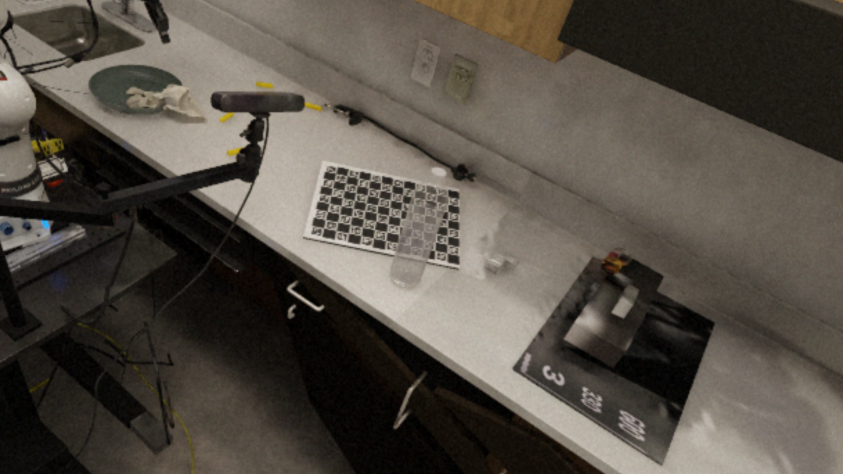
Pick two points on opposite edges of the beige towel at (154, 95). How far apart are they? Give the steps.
Real size ≈ 19.9 cm
Opposite edges: (125, 91), (197, 103)
Apparent size = sqrt((197 - 125)^2 + (103 - 91)^2) = 73 px
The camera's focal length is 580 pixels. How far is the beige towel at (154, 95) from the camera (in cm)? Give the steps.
Distance = focal length * real size / apparent size = 580 * 19.9 / 73 = 158.1 cm
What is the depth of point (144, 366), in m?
2.05
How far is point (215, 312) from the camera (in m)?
2.28
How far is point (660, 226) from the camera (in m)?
1.43
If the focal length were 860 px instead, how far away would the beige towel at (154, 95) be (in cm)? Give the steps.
Distance = focal length * real size / apparent size = 860 * 19.9 / 73 = 234.4 cm
